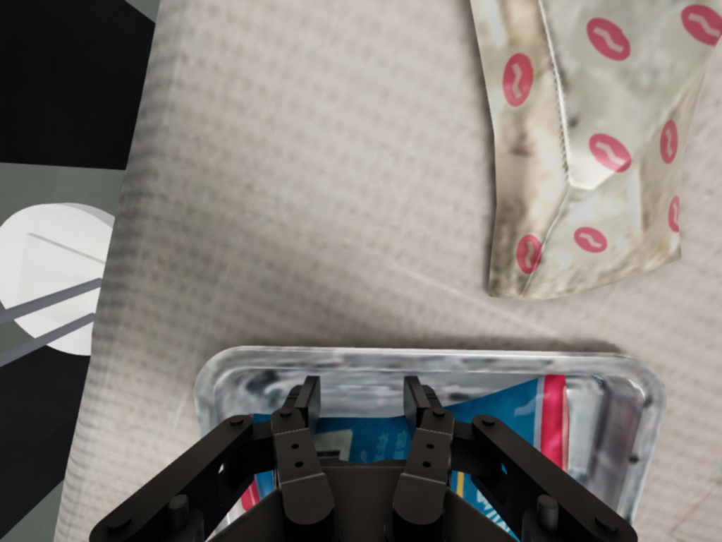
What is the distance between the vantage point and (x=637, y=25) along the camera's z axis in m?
0.112

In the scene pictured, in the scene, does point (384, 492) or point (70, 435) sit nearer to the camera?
point (384, 492)

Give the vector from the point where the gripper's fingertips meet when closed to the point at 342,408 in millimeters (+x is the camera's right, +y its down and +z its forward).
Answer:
(-12, 16, 21)

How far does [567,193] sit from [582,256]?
4.0cm

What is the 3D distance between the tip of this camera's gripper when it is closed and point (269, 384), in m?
0.059

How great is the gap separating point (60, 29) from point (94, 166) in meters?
0.109

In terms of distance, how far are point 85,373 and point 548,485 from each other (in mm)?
656

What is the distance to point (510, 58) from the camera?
0.423 feet

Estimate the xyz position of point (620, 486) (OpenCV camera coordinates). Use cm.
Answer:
(14.9, 12.3, 18.5)

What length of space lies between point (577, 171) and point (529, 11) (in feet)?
0.195

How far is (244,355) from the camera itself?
0.557 ft

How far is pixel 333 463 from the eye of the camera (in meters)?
0.107

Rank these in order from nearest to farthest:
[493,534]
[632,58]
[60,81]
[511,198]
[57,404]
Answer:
[493,534] < [632,58] < [511,198] < [60,81] < [57,404]

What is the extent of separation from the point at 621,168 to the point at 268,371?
0.636 ft

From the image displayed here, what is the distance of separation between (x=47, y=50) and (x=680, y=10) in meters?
0.347

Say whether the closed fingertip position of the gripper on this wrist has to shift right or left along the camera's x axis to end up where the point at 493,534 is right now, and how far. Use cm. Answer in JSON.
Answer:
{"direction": "right", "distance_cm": 3.2}

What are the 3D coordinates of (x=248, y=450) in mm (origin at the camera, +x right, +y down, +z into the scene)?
(-43, 69, 124)

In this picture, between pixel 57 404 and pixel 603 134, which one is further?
pixel 57 404

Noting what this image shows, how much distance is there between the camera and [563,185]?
12.5 centimetres

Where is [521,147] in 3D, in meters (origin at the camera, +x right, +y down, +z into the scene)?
(0.068, -0.053, 0.138)

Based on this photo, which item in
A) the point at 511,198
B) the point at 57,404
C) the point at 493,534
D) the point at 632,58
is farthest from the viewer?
the point at 57,404

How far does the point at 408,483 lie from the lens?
0.279 ft

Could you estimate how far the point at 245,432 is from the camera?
0.123 metres

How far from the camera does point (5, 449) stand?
0.382 meters

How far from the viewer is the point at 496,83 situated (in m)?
0.136

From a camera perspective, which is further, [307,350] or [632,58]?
[307,350]

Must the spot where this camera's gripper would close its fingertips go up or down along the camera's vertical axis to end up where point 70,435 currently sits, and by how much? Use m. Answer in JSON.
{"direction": "down", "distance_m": 0.168}
